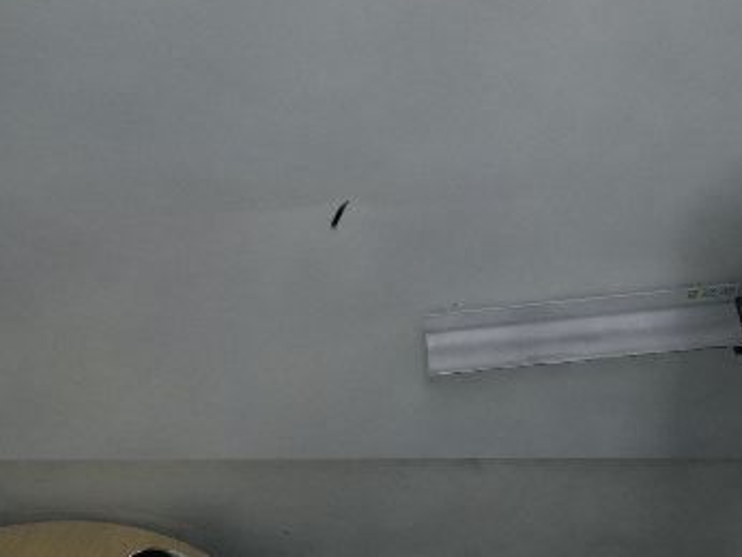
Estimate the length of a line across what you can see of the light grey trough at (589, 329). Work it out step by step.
True size ~ 5.9 cm
Edge pixels: (586, 299), (592, 359)
Size in pixels = sqrt((592 - 586)**2 + (359 - 299)**2) = 60 px
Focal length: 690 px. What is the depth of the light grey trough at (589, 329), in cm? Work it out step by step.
Distance from the camera = focal length * true size / size in pixels = 690 * 5.9 / 60 = 67.9 cm
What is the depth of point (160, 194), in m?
0.59
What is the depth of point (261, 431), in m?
0.78
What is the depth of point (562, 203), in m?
0.61
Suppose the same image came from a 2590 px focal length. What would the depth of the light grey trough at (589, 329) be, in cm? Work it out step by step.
Distance from the camera = focal length * true size / size in pixels = 2590 * 5.9 / 60 = 254.7 cm
